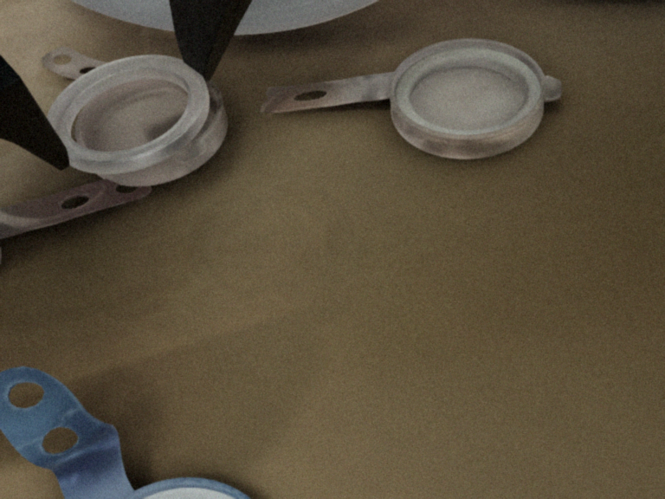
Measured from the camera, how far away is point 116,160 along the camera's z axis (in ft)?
0.847

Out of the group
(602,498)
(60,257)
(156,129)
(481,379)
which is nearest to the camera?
(602,498)

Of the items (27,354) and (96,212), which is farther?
(96,212)

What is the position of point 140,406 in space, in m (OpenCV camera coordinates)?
(-0.060, 0.049, 0.242)

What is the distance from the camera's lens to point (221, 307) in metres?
0.263

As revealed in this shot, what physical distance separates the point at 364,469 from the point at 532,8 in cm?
23.1

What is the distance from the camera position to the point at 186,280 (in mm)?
272

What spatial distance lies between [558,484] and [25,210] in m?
0.211

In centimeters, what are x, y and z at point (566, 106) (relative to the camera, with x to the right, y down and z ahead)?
(9.3, -5.7, 30.6)

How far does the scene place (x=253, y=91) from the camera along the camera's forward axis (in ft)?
1.099

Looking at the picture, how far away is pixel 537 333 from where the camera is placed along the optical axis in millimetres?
242

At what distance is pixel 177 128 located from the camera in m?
0.268

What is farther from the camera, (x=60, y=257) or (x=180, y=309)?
(x=60, y=257)

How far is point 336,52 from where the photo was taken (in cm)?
34.6

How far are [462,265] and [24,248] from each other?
16.4 cm

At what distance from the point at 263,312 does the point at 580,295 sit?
0.104 meters

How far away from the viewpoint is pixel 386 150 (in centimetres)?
30.2
